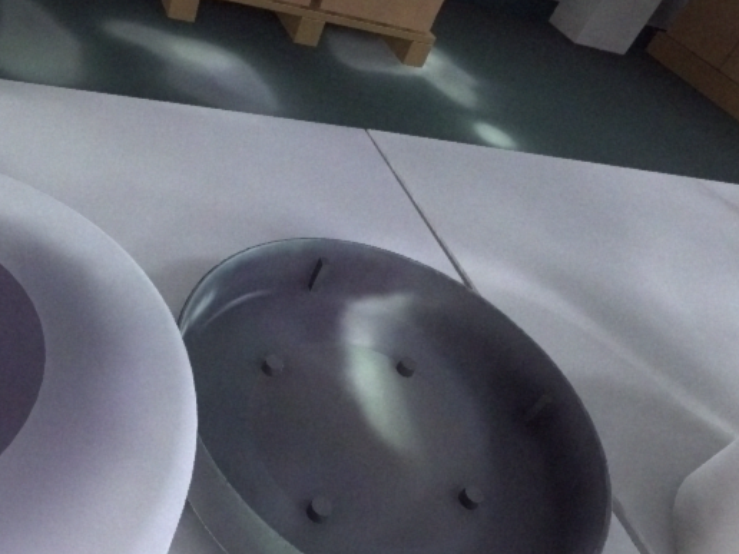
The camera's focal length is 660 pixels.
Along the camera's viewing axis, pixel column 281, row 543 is 18 cm out.
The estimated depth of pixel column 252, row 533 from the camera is 19 cm.
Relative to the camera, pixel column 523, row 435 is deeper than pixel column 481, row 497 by 4 cm.
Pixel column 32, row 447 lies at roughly 12 cm from the camera.
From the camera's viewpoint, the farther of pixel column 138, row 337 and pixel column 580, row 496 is pixel column 580, row 496.
